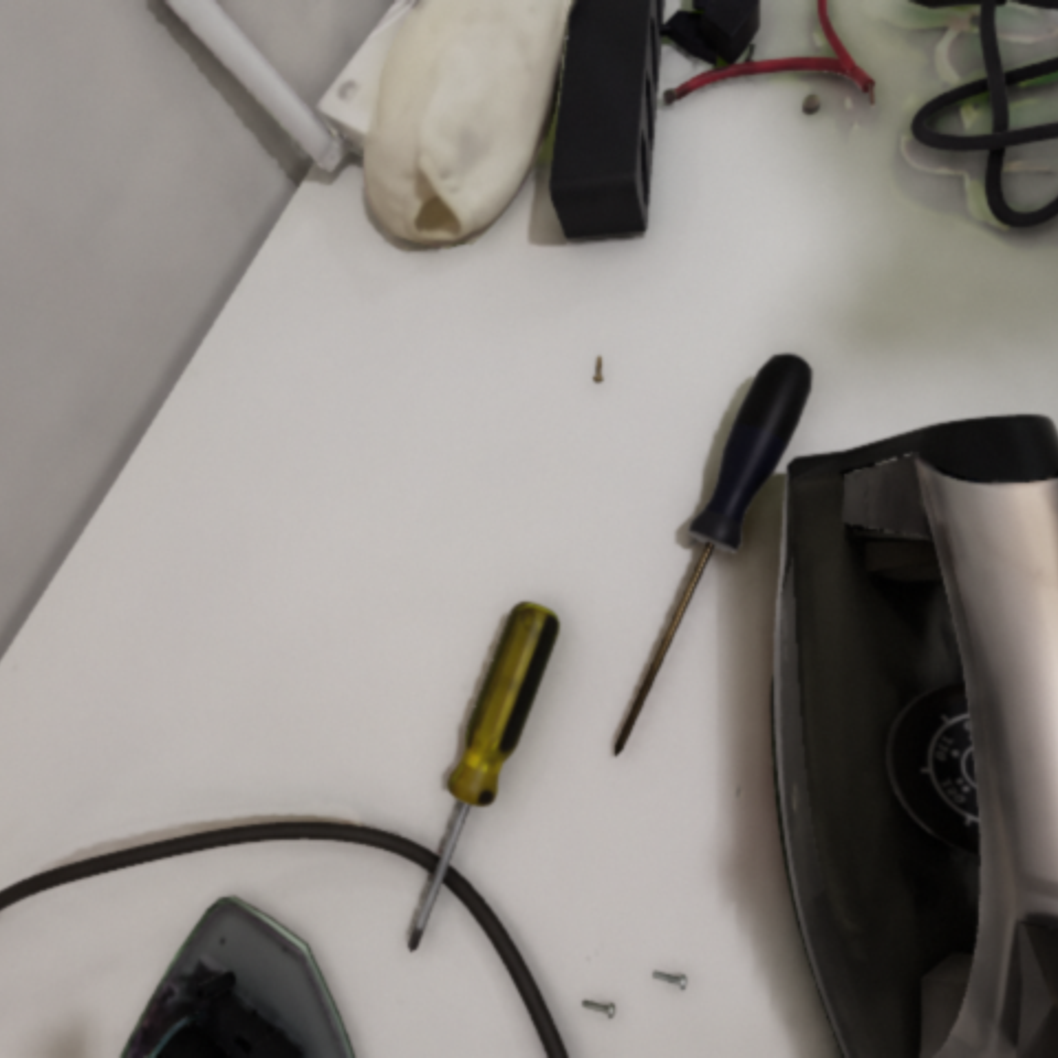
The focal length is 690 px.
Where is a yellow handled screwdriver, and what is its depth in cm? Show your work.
Position in the image: (514, 675)
Edge pixels: (410, 952), (540, 604)
Span in the image = sqrt((540 - 410)**2 + (952 - 604)**2) = 371 px
True span ~ 15.4 cm
Distance from the camera = focal length * true span / span in the image = 690 * 15.4 / 371 = 28.6 cm
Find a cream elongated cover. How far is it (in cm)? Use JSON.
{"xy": [444, 71], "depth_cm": 37.4}
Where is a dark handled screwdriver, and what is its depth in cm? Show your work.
Position in the image: (768, 437)
Edge pixels: (614, 754), (796, 355)
Span in the image = sqrt((796 - 614)**2 + (754 - 355)**2) = 439 px
True span ~ 18.8 cm
Distance from the camera = focal length * true span / span in the image = 690 * 18.8 / 439 = 29.5 cm
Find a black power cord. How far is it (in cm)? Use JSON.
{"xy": [360, 838], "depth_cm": 30.5}
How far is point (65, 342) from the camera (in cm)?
37.4
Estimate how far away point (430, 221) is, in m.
0.389
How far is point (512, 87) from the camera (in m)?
0.370
